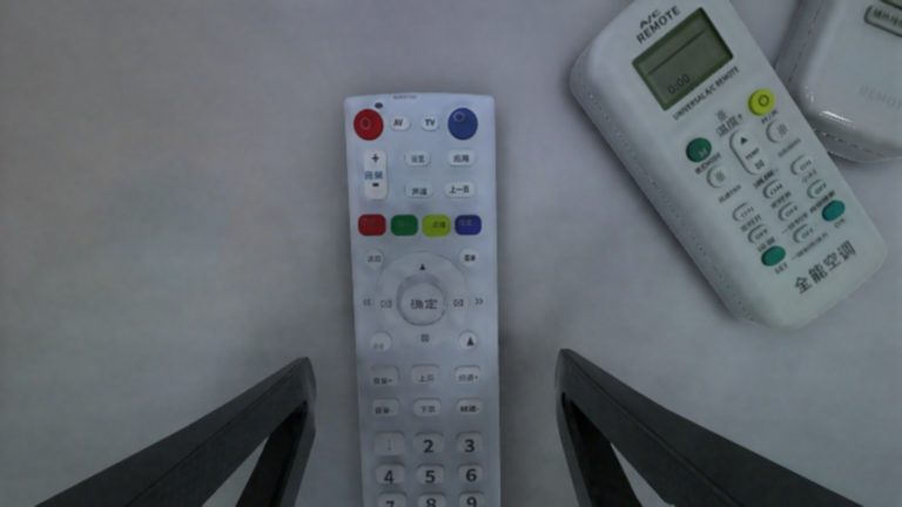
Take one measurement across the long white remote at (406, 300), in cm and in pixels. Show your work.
Real span ≈ 4.8 cm
Opposite edges: (353, 301), (497, 299)
Span in pixels = √((497 - 353)² + (301 - 299)²) = 144 px
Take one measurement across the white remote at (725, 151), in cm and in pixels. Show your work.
Real span ≈ 12.2 cm
Opposite edges: (623, 10), (835, 303)
Span in pixels = √((835 - 623)² + (303 - 10)²) = 362 px
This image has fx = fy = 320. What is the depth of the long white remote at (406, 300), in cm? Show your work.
Distance = focal length × real span / span in pixels = 320 × 4.8 / 144 = 10.7 cm
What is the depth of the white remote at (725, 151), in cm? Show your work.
Distance = focal length × real span / span in pixels = 320 × 12.2 / 362 = 10.8 cm
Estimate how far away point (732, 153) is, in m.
0.105
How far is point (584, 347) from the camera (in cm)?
13.2
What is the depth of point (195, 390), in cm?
12.9
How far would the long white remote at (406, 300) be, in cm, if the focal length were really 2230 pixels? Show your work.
Distance = focal length × real span / span in pixels = 2230 × 4.8 / 144 = 74.3 cm
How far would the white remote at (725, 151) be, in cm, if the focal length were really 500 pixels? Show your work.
Distance = focal length × real span / span in pixels = 500 × 12.2 / 362 = 16.9 cm
